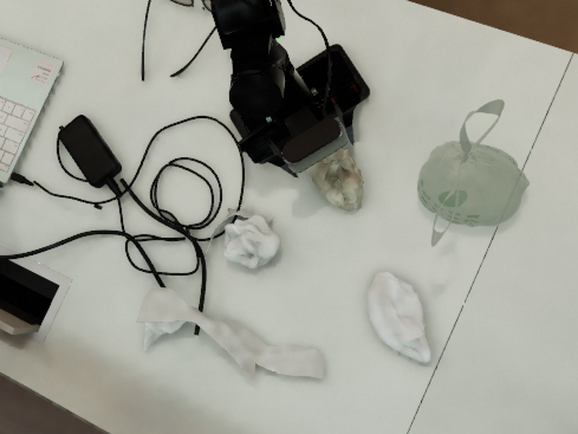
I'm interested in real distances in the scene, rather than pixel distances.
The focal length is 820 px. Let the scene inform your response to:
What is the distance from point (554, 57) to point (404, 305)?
38.2cm

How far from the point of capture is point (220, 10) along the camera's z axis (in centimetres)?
92.2

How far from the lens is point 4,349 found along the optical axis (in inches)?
46.52

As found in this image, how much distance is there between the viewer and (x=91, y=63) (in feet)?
4.07

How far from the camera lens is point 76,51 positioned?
1252mm

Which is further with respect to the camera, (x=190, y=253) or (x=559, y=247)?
(x=190, y=253)

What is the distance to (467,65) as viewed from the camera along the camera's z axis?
111.0 cm

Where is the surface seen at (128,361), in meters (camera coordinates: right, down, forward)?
(-0.225, 0.202, 1.136)

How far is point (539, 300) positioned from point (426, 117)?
0.923 feet

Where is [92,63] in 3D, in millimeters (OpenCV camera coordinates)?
(-300, -235, 1241)

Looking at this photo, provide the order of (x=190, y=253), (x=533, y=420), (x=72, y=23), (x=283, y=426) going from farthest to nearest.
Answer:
(x=72, y=23)
(x=190, y=253)
(x=283, y=426)
(x=533, y=420)

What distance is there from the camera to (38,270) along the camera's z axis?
1.19m

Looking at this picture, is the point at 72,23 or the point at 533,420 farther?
the point at 72,23

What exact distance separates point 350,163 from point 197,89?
0.27 metres

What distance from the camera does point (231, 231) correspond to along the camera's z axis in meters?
1.08

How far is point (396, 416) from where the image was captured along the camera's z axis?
1.04m

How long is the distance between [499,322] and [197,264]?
1.333 ft
